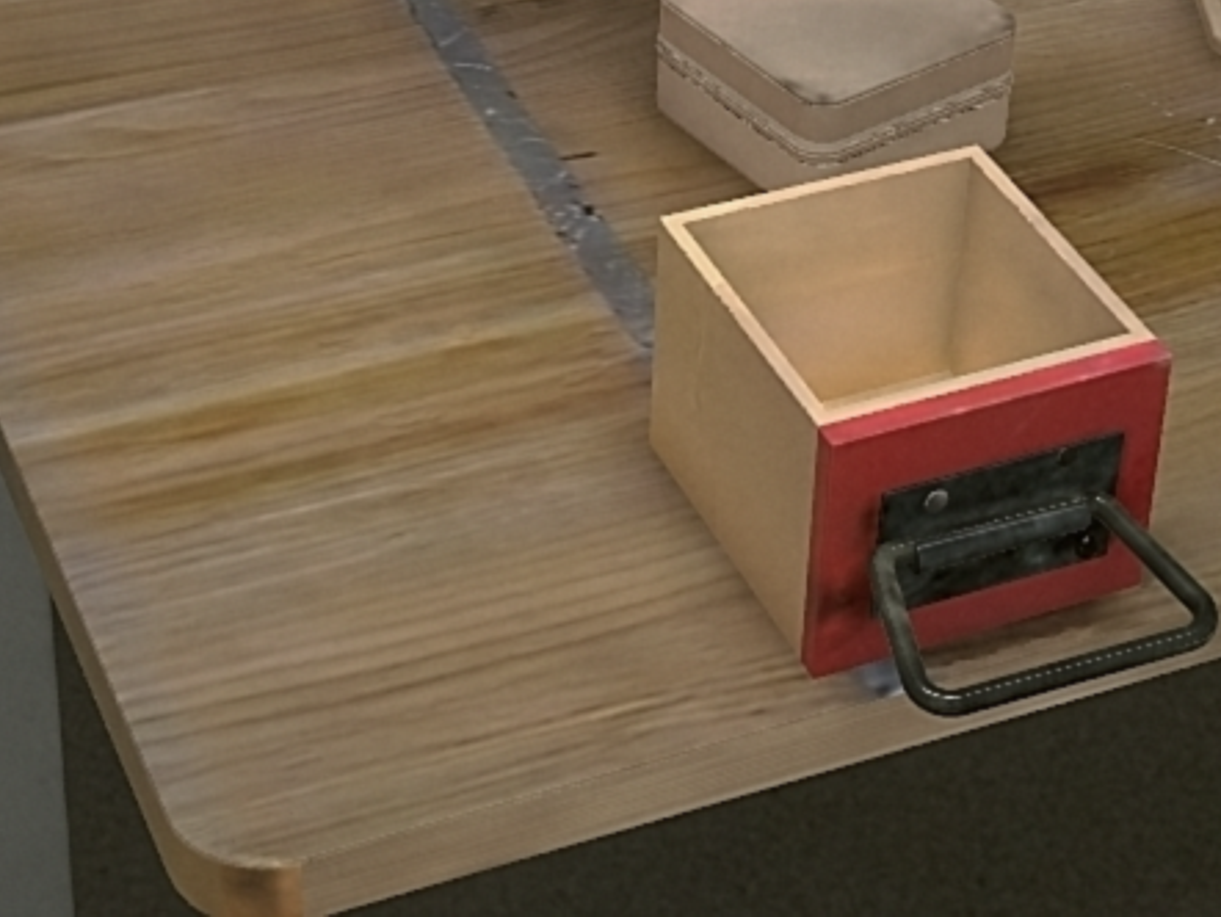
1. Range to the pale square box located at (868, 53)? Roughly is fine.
Around 49 inches
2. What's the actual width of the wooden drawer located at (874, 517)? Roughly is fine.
Around 6 inches
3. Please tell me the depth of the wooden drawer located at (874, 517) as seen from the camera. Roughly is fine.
Around 40 inches
